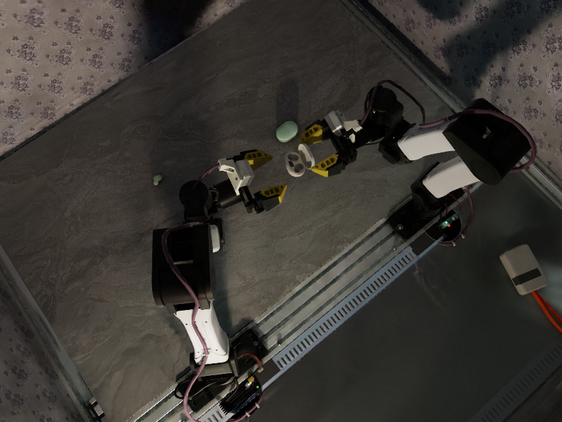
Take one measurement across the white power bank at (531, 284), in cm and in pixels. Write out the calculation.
Physical size ≈ 19.4 cm
Endpoints: (512, 248), (554, 326)
Apparent size = √((554 - 512)² + (326 - 248)²) = 89 px
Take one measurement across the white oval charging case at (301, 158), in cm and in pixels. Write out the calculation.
Physical size ≈ 6.5 cm
Endpoints: (286, 169), (311, 152)
Apparent size = √((311 - 286)² + (169 - 152)²) = 30 px
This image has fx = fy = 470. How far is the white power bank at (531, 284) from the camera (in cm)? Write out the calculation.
Depth = focal length × physical size / apparent size = 470 × 19.4 / 89 = 102.4 cm
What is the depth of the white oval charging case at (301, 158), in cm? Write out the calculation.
Depth = focal length × physical size / apparent size = 470 × 6.5 / 30 = 101.8 cm
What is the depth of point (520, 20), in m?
1.002
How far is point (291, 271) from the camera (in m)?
1.112
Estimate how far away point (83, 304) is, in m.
1.089
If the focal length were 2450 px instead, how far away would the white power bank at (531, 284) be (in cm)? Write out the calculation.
Depth = focal length × physical size / apparent size = 2450 × 19.4 / 89 = 534.0 cm
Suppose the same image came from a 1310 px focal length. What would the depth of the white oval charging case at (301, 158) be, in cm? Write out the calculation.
Depth = focal length × physical size / apparent size = 1310 × 6.5 / 30 = 283.8 cm
